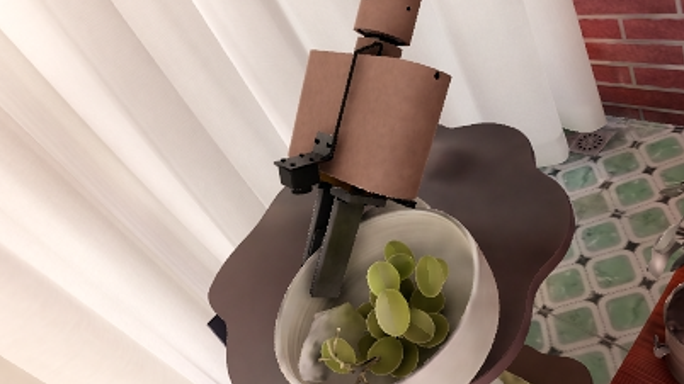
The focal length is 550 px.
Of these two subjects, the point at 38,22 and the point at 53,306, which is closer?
the point at 53,306

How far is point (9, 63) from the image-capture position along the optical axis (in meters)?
0.659

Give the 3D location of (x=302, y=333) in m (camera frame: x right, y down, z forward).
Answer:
(-0.030, 0.113, 0.444)

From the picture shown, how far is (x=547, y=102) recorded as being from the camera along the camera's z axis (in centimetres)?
116.6

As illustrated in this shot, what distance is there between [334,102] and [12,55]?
1.394 ft

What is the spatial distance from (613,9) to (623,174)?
1.289 feet

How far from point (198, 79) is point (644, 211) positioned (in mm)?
988

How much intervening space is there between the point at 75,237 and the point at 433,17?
26.85 inches

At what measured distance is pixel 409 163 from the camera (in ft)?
1.279

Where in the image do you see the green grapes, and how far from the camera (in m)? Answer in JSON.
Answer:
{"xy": [395, 284], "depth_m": 0.375}

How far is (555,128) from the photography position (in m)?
1.205

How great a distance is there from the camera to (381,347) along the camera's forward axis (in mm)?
371

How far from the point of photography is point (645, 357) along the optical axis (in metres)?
0.468

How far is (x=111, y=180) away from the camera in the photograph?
2.394 ft

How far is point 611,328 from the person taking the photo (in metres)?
1.020

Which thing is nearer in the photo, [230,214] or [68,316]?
[68,316]

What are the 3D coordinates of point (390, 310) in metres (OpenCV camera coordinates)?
(0.032, 0.076, 0.353)

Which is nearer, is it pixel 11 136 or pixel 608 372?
pixel 11 136
